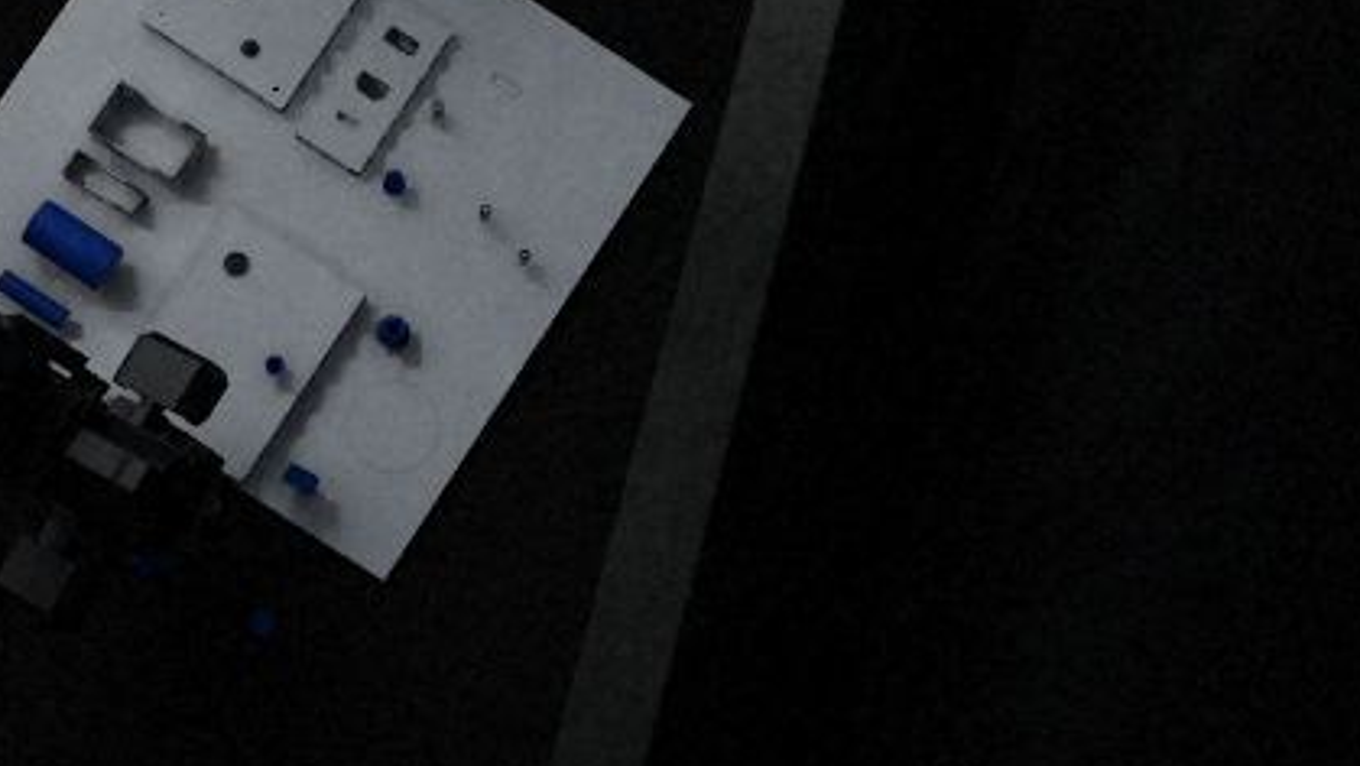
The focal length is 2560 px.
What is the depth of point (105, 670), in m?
1.663
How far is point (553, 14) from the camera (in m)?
1.724
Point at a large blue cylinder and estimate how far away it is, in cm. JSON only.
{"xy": [79, 258], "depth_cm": 164.8}
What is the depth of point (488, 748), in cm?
168.0
